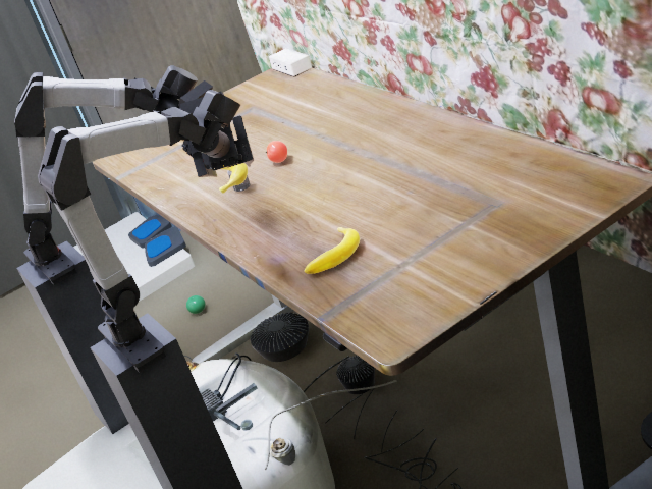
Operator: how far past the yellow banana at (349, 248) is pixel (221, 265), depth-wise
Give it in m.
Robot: 1.80
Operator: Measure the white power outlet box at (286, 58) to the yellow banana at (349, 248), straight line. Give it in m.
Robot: 1.15
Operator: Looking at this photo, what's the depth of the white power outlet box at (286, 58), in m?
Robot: 2.91
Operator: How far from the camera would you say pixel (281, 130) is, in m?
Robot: 2.58
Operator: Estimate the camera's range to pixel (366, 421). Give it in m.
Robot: 2.78
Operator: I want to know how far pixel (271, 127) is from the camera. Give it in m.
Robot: 2.62
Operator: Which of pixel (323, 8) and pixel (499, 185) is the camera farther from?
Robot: pixel (323, 8)
